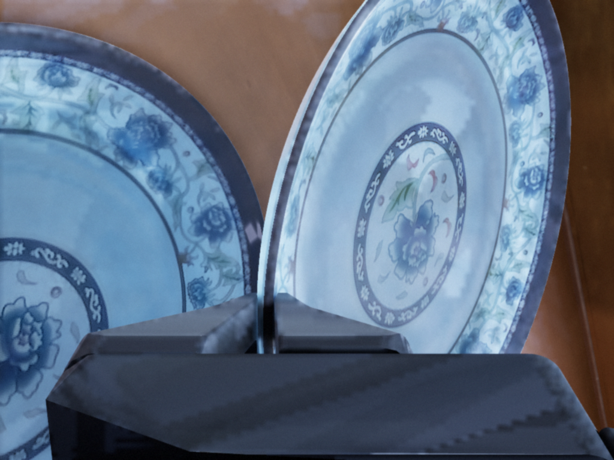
Q1. Give me the range from the camera to the point at (111, 194). Give it in millimetres. Digits only.
A1. 208

Q2. Let me know the depth of the point at (63, 78). Give it in millimetres. Digits only.
A2. 180

Q3. the point at (222, 300) vs the point at (17, 216), which is further away
A3. point at (222, 300)

Q4. What's the as-the-crow-flies distance from the point at (63, 78) to the point at (516, 176) (millimetres)? Digits only.
A4. 177

Q5. When you look at this photo, can you tell me which of the two, the point at (211, 172) or the point at (516, 176), is positioned farther away from the camera that took it?
A5. point at (516, 176)

Q6. Where along the depth axis is the point at (475, 238), counting from the camera (millimetres)? Digits only.
A6. 273

